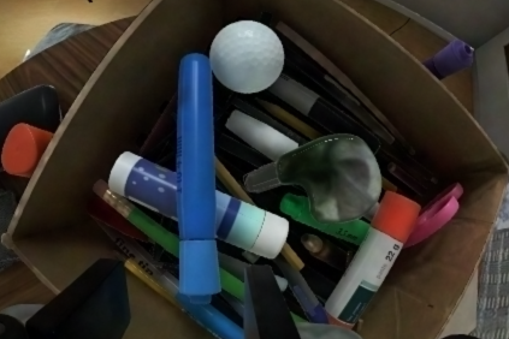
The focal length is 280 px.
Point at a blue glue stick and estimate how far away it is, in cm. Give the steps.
Location: (155, 185)
Endpoints: (140, 204), (158, 164)
Span in pixels = √((158 − 140)² + (204 − 164)²) = 44 px
True span ≈ 2.2 cm
Depth = focal length × true span / span in pixels = 280 × 2.2 / 44 = 14.0 cm
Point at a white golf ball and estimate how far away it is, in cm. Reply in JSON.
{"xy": [258, 53], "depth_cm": 12.9}
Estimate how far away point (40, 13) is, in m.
1.261
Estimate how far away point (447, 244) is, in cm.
13.8
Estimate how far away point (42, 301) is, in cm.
20.7
